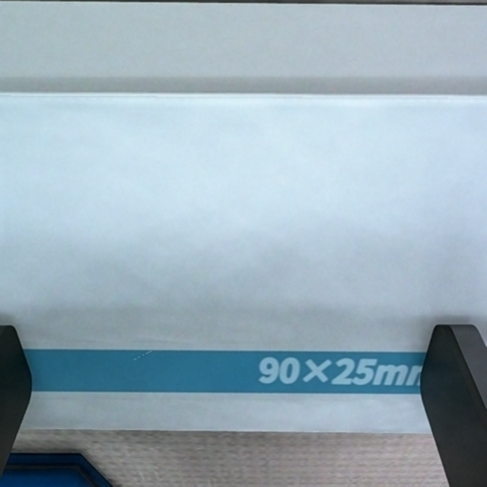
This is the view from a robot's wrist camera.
lateral correction for the spot at pixel (298, 25)	Right
remaining stroke from fingertips to the spot at pixel (298, 25)	1.2cm
gripper advance to level with the spot at pixel (78, 443)	8.2cm
tool tip to the spot at pixel (348, 455) along axis	8.6cm
gripper lateral delta to the spot at pixel (348, 455)	6.1cm right
